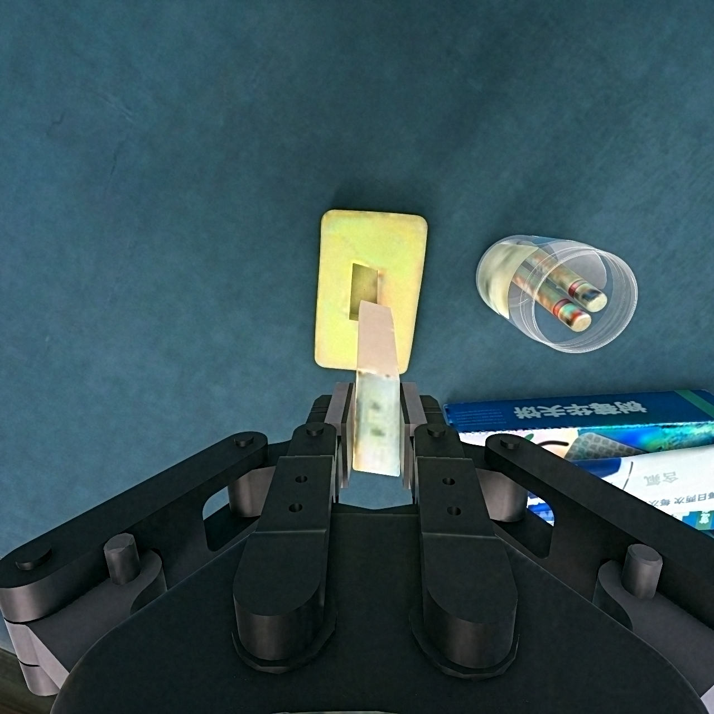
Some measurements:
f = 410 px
**Question:** Distance from camera to the stick seen at <581, 290>: does it exceed 17 inches? Answer yes or no.
**Answer:** no

**Question:** Estimate how far from the lens the small block seen at <374, 374> is. Use inches. Digits only.
**Answer:** 5.3

**Question:** Which sits closer to the camera, the surface at <291, 172> or the surface at <517, 441>, in this frame?
**Answer:** surface at <517, 441>

**Question:** the surface at <157, 11> further than 25 inches from cam
Answer yes or no.
**Answer:** no

